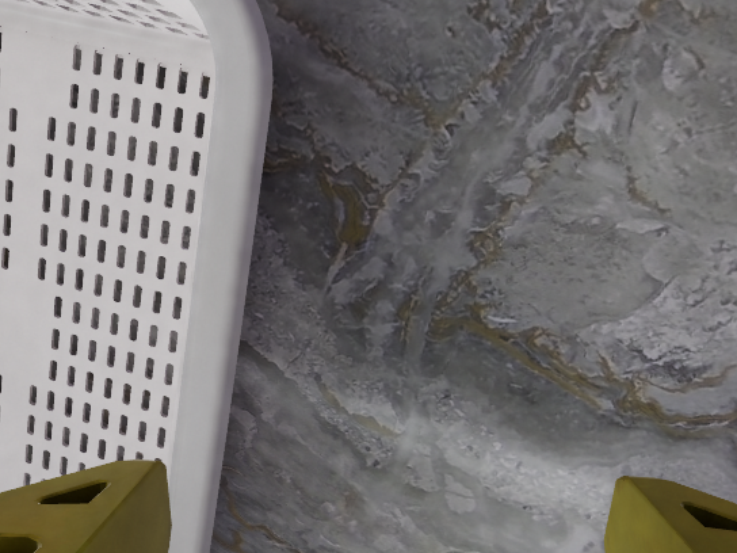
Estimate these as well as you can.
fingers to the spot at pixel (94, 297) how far 9.3 inches.
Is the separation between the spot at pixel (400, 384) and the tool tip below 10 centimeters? No.
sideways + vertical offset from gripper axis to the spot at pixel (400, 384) 0.3 inches to the right, 4.1 inches down.
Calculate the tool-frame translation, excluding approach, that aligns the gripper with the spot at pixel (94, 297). 4.7 inches to the left, 3.3 inches down.
